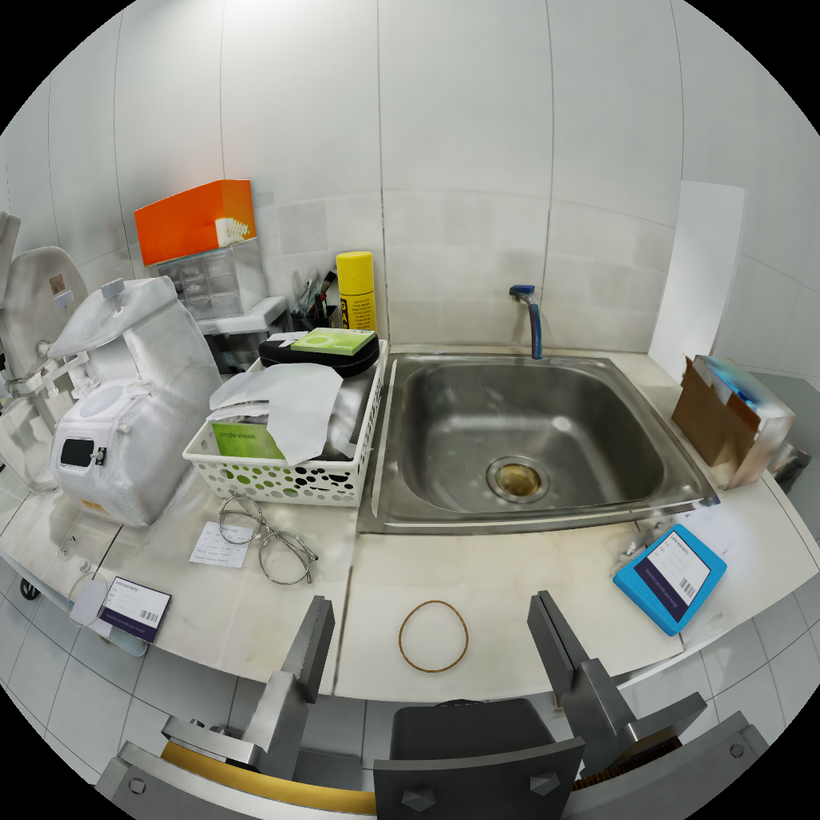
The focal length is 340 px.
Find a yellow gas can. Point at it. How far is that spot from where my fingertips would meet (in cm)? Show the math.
Where the fingertips would meet: pixel (432, 614), depth ≈ 11.8 cm
Yellow gas can: pixel (360, 282), depth ≈ 55.4 cm
Ahead = object depth - fingertip depth = 55.4 - 11.8 = 43.6 cm
Right of the fingertips ≈ -9.4 cm
Down from the fingertips ≈ -30.1 cm
Straight-line distance = sqrt(ahead^2 + right^2 + down^2) = sqrt(43.6^2 + (-9.4)^2 + (-30.1)^2) = 53.8 cm
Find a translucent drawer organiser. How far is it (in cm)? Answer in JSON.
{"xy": [216, 269], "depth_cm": 49.3}
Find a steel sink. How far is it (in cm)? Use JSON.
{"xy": [512, 468], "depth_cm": 61.0}
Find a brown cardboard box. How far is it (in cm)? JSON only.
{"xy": [721, 390], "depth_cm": 33.3}
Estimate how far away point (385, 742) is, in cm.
65.2
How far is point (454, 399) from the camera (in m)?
0.67
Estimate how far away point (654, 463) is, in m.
0.41
